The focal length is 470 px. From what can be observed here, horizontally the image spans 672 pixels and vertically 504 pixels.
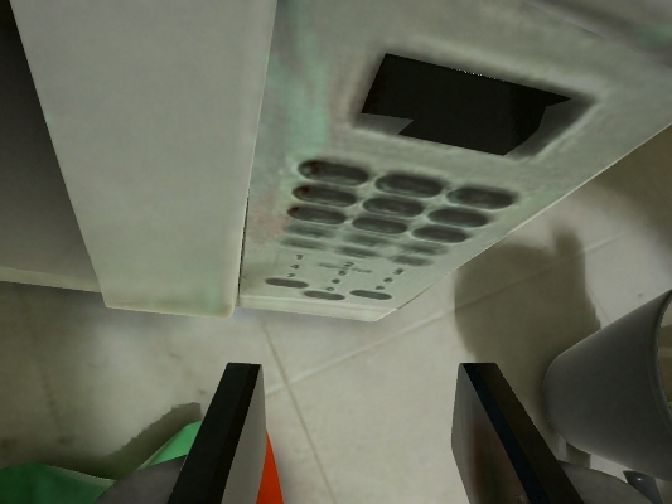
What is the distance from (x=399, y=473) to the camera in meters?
0.254

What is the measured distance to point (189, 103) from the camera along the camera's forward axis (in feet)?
0.221

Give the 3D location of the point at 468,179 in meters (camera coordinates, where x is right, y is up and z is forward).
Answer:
(0.031, 0.017, 0.110)

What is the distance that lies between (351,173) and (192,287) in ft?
0.167

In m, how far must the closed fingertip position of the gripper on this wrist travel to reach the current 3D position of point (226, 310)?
0.063

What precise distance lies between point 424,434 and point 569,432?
82mm

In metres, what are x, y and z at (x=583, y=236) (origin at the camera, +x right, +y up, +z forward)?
(0.178, 0.011, 0.337)

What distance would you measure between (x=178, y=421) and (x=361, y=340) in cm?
10.8

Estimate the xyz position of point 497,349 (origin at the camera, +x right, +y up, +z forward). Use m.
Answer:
(0.101, -0.061, 0.292)

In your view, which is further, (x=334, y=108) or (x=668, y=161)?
(x=668, y=161)

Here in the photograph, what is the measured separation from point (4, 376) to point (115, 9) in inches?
9.34

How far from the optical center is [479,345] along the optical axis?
0.951 ft

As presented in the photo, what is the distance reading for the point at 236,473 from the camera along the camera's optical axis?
7.1cm

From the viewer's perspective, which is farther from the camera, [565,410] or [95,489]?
[565,410]

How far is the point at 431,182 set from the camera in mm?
112

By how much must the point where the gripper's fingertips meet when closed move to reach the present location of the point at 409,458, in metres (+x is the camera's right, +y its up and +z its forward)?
(0.035, -0.083, 0.158)

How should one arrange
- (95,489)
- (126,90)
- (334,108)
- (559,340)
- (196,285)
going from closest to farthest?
(126,90)
(334,108)
(196,285)
(95,489)
(559,340)

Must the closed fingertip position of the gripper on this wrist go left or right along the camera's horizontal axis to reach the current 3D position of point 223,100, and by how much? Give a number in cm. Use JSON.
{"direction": "left", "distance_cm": 2.2}

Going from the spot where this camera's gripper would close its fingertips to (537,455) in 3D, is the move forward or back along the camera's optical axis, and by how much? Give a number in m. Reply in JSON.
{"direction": "back", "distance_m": 0.031}

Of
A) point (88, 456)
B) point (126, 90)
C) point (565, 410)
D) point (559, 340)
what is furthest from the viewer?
point (559, 340)

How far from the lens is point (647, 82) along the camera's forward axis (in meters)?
0.077

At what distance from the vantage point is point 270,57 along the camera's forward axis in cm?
7.8

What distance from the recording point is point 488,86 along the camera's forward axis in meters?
0.081

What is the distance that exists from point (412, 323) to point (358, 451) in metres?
0.080

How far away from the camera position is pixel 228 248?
0.099 metres

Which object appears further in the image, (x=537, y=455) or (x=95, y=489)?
(x=95, y=489)

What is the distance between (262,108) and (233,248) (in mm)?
29
